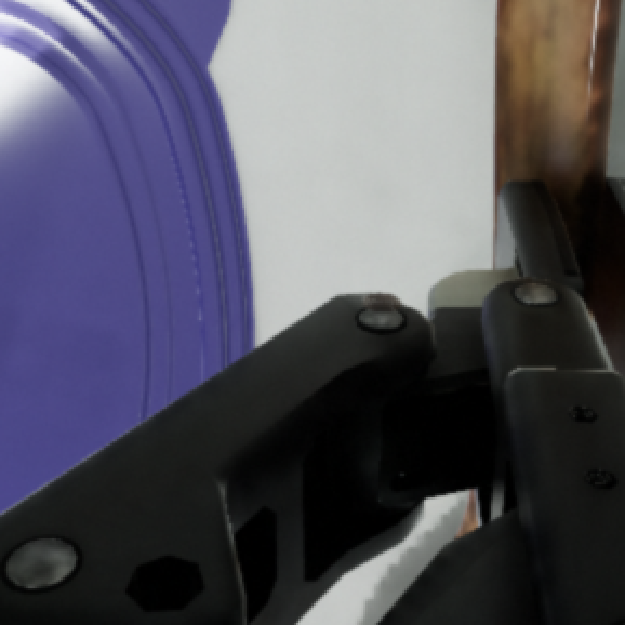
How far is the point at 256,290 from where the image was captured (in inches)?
9.26

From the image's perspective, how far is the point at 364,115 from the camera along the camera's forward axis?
218mm

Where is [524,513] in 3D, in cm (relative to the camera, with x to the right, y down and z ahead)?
(1.7, 1.6, 8.8)

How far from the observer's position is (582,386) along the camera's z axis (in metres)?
0.098

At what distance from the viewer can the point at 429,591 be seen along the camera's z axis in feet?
0.291

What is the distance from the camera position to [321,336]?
11.6cm

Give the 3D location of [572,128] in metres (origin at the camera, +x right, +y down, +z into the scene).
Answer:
(0.038, -0.027, 0.154)

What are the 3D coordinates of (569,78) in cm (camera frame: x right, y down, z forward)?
(3.7, -3.4, 15.1)

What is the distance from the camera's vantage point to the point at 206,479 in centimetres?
9.5

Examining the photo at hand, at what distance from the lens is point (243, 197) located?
227 millimetres

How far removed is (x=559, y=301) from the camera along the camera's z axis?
0.121 m

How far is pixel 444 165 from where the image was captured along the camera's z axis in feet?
0.724
